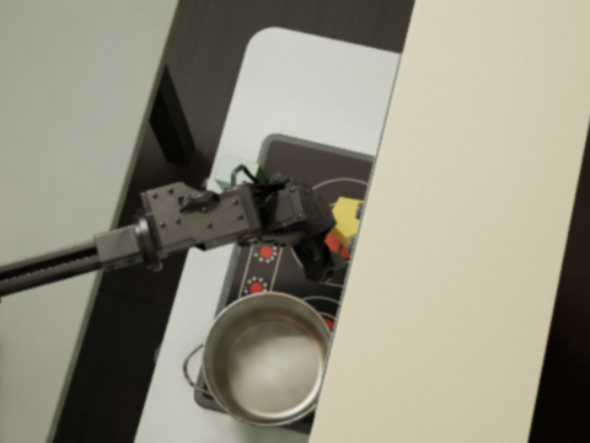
Point (x=540, y=153) and the pot at (x=289, y=347): distance?
1) 170.5cm
2) 85.9cm
3) 43.2cm
3
Estimate how far point (x=425, y=52) lies from point (x=354, y=406) in the physical scene.
1) 22.6cm
2) 12.0cm
1
When you look at this picture and think about how far things are from the camera, which would you say is nearer, the pot at (x=289, y=347) or point (x=354, y=406)?
1) point (x=354, y=406)
2) the pot at (x=289, y=347)
1
quick check: point (x=425, y=52) or point (x=203, y=202) closer to cam?
1) point (x=203, y=202)
2) point (x=425, y=52)
2
Measured from the camera, is point (x=216, y=22) farther than point (x=17, y=425)?
1) No
2) Yes
2
If you measured straight from point (x=216, y=22) to point (x=17, y=425) with a ruler, what would you get?
1) 80.2cm
2) 49.6cm
1
From the camera, how far is point (x=540, y=153)?
1) 121.6cm
2) 212.1cm
3) 40.0cm
4) 69.8cm
4
